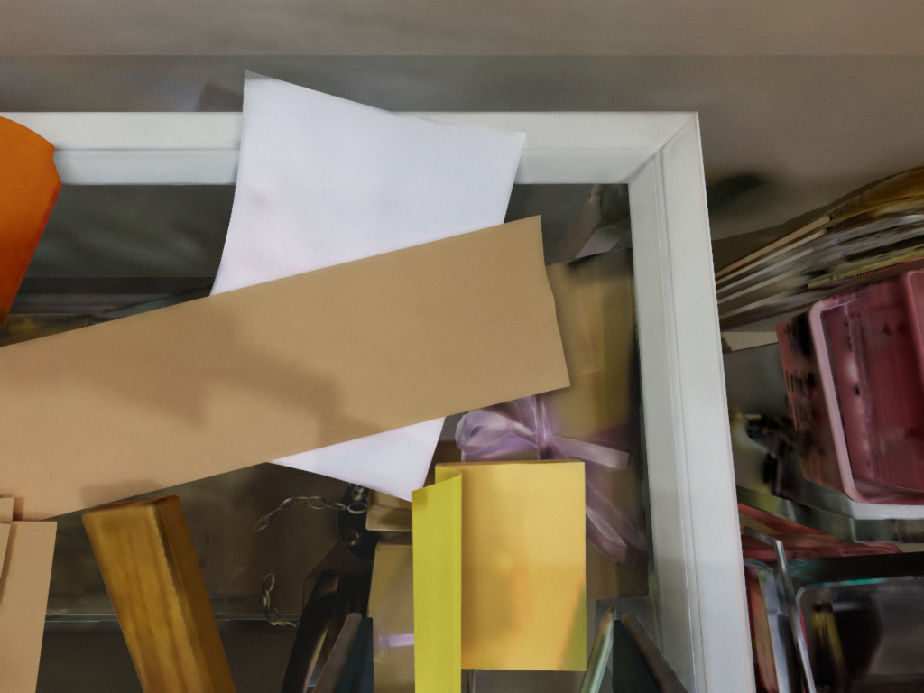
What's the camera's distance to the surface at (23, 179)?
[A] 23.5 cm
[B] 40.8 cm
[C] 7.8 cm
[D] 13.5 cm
[A]
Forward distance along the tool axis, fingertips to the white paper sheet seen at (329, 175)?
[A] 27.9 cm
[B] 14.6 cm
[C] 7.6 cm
[B]
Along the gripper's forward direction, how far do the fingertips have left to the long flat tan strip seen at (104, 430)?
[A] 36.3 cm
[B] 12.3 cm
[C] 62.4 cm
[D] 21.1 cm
[B]
